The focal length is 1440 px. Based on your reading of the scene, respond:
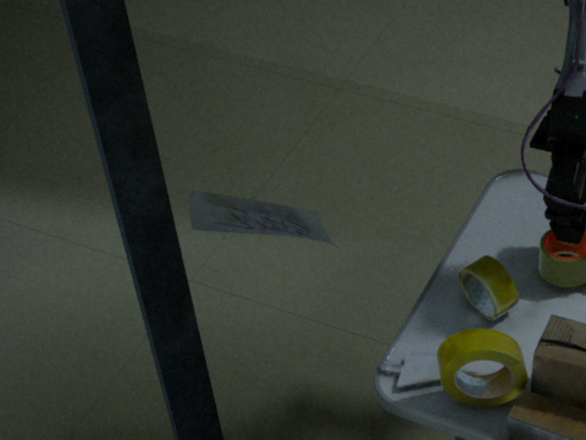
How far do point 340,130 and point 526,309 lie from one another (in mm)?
1586

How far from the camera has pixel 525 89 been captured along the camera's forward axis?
3.91 m

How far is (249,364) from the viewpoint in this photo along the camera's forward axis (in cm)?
330.2

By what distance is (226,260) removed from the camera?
11.668 ft

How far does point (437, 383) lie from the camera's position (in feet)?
7.43

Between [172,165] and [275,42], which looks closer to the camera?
[172,165]

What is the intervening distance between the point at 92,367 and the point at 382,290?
27.74 inches

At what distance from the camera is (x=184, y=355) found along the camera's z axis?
2313 mm

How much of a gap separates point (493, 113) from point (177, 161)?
0.86m

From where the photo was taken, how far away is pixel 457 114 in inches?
152.35

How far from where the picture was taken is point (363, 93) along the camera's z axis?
3977 millimetres

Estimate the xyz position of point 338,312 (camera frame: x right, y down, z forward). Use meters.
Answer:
(0.108, 0.217, 3.390)

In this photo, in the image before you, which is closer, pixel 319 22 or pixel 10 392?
pixel 10 392

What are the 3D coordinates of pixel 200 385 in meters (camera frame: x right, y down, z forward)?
(-0.153, 0.274, 2.393)

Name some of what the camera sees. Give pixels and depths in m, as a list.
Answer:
- yellow tape roll [471,394]: 2.204 m

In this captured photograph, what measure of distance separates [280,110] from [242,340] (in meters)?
0.84

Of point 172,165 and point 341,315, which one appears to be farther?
point 172,165

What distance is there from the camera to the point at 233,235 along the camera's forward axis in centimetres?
362.0
